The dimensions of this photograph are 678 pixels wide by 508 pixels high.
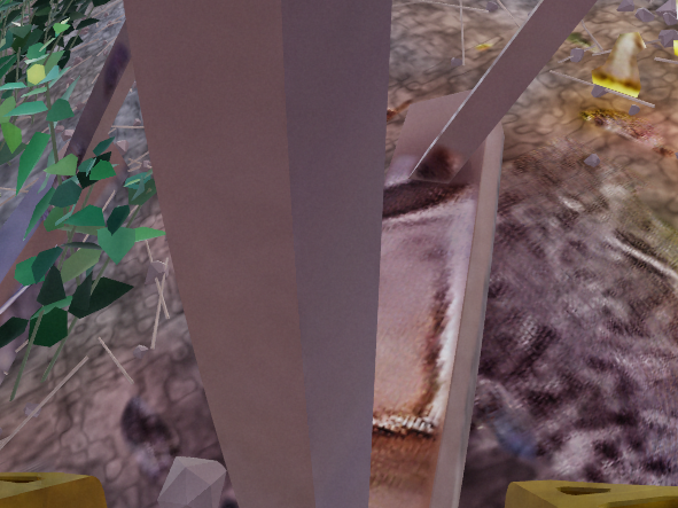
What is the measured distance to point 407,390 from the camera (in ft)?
0.642

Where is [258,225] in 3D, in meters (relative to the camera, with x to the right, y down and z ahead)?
(-0.007, -0.003, 0.060)

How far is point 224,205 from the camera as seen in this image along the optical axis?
0.200ft

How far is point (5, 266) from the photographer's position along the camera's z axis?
0.322m

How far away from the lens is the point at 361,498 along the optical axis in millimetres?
117

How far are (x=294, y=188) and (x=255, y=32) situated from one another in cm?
1.4

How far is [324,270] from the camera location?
0.217 ft

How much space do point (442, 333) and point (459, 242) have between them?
39 mm

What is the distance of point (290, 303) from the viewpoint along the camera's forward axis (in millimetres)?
64

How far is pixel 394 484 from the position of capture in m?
0.176

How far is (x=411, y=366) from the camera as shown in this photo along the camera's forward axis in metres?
0.201

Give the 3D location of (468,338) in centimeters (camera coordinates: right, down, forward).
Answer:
(4.3, 2.8, 21.6)

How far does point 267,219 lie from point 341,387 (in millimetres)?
33

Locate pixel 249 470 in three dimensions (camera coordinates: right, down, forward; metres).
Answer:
(-0.014, 0.033, 0.098)

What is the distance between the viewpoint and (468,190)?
0.812 ft
